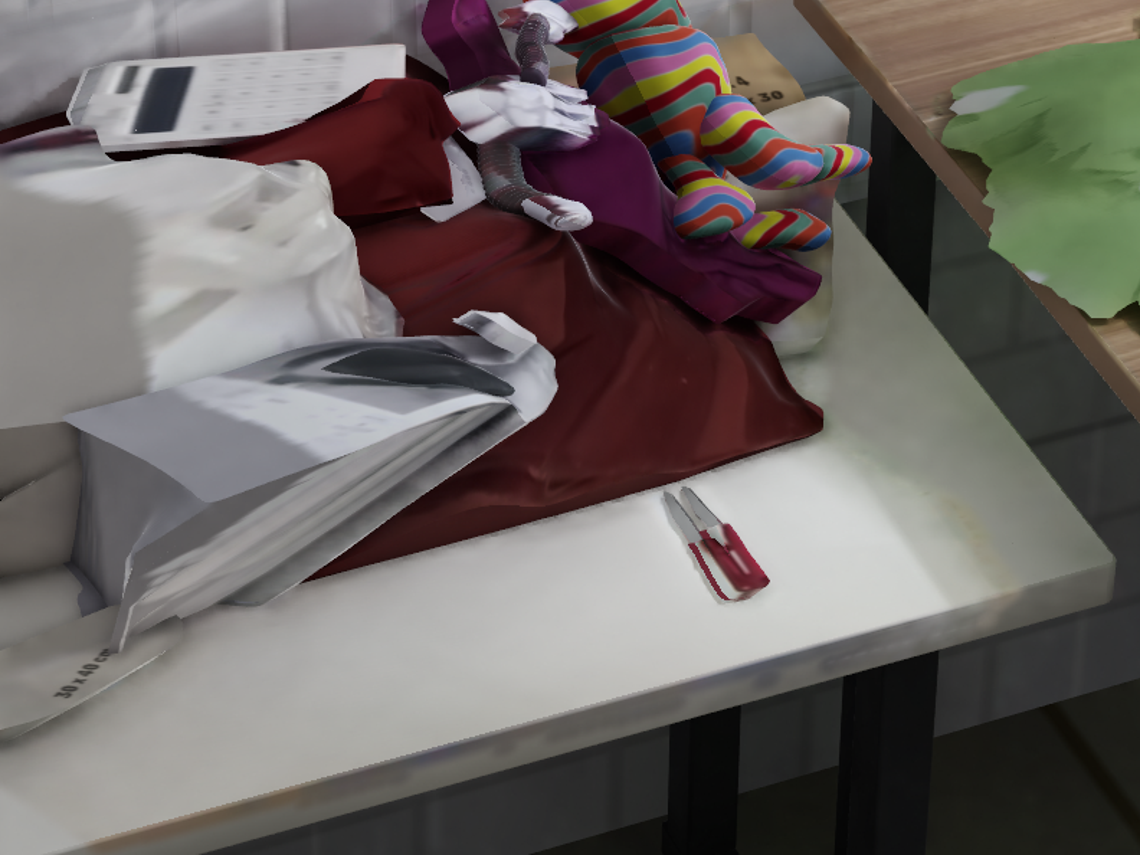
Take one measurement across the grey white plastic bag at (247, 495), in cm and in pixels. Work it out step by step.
True span ≈ 13.4 cm
Edge pixels: (187, 383), (296, 585)
Span in the image = √((296 − 187)² + (585 − 383)²) = 230 px
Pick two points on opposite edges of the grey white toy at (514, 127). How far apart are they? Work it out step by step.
True span ≈ 7.5 cm
Edge pixels: (473, 141), (588, 104)
Span in the image = √((588 − 473)² + (141 − 104)²) = 121 px
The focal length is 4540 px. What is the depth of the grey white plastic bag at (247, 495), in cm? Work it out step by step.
Distance = focal length × true span ÷ span in the image = 4540 × 13.4 ÷ 230 = 264.5 cm
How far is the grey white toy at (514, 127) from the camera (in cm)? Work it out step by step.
Distance = focal length × true span ÷ span in the image = 4540 × 7.5 ÷ 121 = 281.4 cm
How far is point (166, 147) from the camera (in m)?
2.698
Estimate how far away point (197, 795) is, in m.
2.430
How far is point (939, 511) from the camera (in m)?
2.659
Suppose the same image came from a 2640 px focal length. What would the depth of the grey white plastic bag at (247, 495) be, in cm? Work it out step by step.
Distance = focal length × true span ÷ span in the image = 2640 × 13.4 ÷ 230 = 153.8 cm
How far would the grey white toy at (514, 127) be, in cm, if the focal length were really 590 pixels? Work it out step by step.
Distance = focal length × true span ÷ span in the image = 590 × 7.5 ÷ 121 = 36.6 cm
